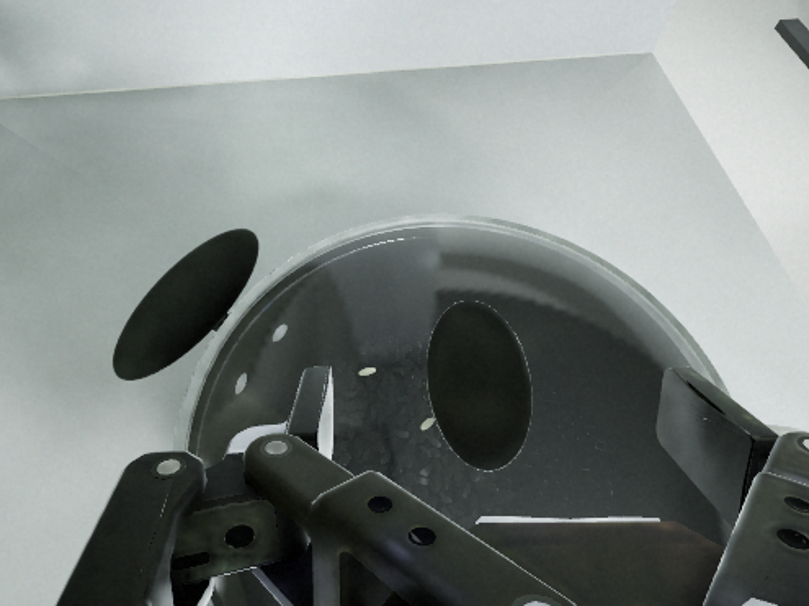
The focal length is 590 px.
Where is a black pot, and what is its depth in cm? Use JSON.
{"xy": [193, 312], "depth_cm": 28.0}
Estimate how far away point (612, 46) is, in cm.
55.5
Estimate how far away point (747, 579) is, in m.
0.07
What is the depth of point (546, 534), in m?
0.09
